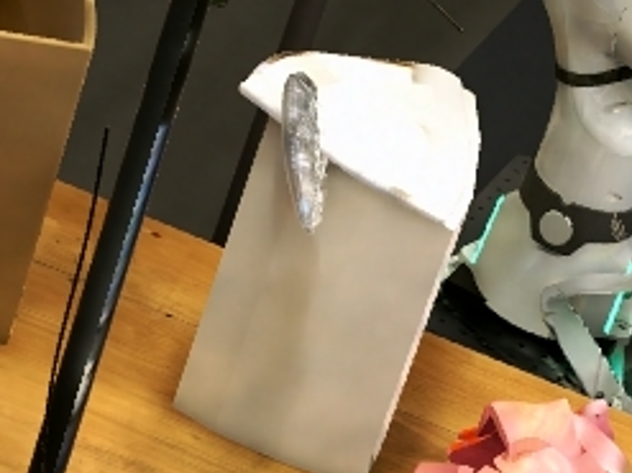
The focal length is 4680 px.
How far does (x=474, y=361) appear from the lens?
427.2 cm

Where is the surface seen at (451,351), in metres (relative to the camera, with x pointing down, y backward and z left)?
(0.105, -4.276, -0.124)

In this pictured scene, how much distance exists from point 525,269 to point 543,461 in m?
0.594

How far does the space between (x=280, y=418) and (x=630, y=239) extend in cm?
59.9

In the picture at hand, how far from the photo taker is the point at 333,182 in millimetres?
3910

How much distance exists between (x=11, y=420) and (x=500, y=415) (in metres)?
0.420

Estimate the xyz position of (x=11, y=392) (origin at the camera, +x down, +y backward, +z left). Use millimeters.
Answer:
(133, -4017, 260)

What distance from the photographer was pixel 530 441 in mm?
3907

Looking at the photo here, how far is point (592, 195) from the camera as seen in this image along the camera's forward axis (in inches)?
174.43

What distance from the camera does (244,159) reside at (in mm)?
4978

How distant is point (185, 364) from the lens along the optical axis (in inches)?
162.65

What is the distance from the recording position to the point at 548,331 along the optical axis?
4.494 metres

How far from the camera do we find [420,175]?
393.7 cm

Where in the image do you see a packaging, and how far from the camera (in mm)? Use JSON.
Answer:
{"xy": [298, 356], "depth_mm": 3994}
